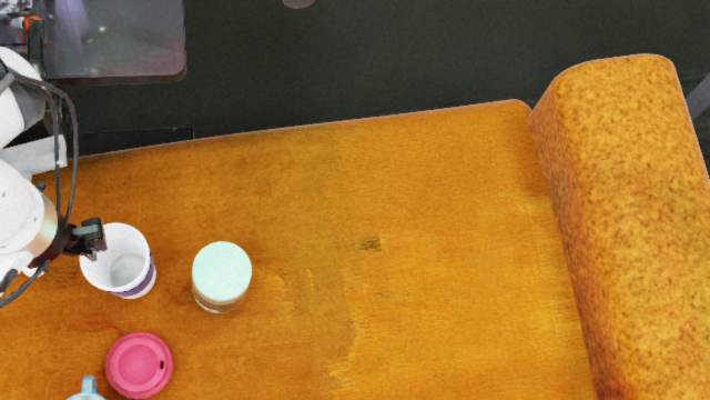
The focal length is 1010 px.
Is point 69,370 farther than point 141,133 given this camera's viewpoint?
No

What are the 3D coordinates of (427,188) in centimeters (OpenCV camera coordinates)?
(11.5, -1.8, 159.7)

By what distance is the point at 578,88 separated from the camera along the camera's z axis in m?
1.50

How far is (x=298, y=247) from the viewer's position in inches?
60.80

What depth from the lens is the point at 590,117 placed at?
1480 millimetres

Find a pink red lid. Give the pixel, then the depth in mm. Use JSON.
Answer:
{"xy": [131, 372], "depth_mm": 1446}

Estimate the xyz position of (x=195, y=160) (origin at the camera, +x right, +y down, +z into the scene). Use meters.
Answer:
(-0.251, -0.062, 1.597)

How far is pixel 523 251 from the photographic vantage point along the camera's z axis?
157.5 centimetres

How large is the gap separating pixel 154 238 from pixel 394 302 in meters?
0.37

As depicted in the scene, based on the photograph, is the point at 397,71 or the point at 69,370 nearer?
the point at 69,370

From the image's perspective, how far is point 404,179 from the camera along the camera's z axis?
1599mm

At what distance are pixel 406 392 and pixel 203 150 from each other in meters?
0.49

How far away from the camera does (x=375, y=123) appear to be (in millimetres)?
1648

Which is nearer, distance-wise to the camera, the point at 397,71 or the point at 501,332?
the point at 501,332

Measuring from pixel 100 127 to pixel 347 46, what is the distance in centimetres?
54.4

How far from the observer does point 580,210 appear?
4.884ft

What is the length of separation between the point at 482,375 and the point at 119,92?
1.00 meters

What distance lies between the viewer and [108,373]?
1.45 metres
